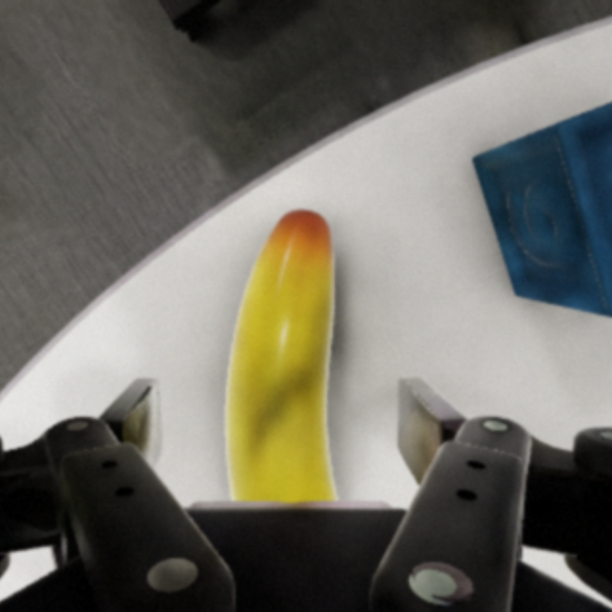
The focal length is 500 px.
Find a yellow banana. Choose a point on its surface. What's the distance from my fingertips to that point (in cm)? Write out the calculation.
Where the fingertips would meet: pixel (275, 404), depth ≈ 14.9 cm
Yellow banana: pixel (287, 272), depth ≈ 15.6 cm
Forward = object depth − fingertip depth = 15.6 − 14.9 = 0.7 cm
Right of the fingertips ≈ 0.4 cm
Down from the fingertips ≈ -4.0 cm
Distance = √(forward² + right² + down²) = √(0.7² + 0.4² + (-4.0)²) = 4.1 cm
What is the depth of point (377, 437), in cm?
19.3
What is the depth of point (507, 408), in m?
0.191
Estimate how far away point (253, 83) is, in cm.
88.0
